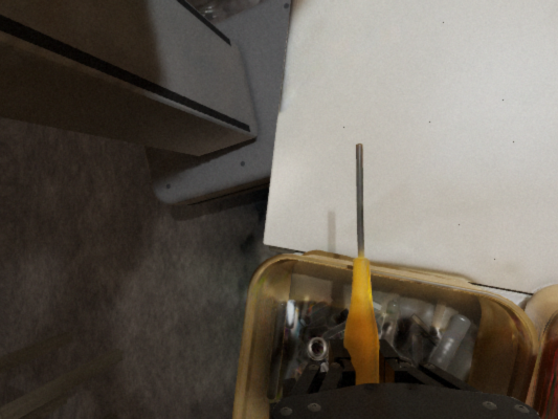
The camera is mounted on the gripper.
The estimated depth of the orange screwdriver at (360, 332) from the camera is 6.7 inches.
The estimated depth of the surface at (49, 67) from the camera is 14.2 inches.
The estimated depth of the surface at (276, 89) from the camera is 31.9 inches.
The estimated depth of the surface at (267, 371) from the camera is 10.6 inches.
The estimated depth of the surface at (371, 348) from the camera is 6.7 inches.
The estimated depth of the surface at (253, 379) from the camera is 9.8 inches.
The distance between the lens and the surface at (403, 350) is 9.7 inches.
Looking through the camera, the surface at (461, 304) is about 9.3 inches away.
